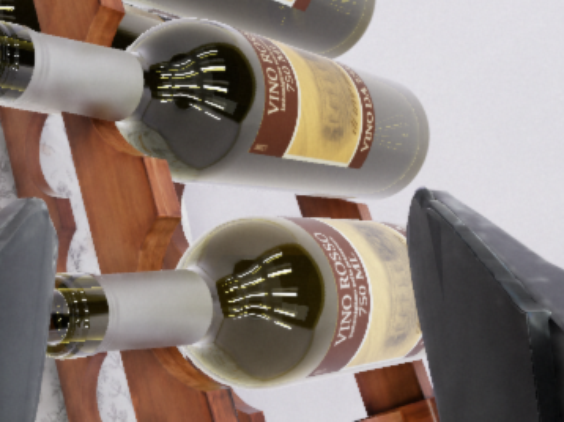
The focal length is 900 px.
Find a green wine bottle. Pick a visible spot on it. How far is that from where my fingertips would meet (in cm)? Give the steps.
Where the fingertips would meet: at (225, 184), depth ≈ 14.3 cm
Green wine bottle: at (281, 331), depth ≈ 35.1 cm
Ahead = object depth - fingertip depth = 35.1 - 14.3 = 20.8 cm
Right of the fingertips ≈ 2.7 cm
Down from the fingertips ≈ 5.5 cm
Total distance = √(ahead² + right² + down²) = √(20.8² + 2.7² + 5.5²) = 21.7 cm
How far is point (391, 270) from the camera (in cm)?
40.8
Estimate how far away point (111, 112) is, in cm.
35.9
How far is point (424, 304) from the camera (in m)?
0.141
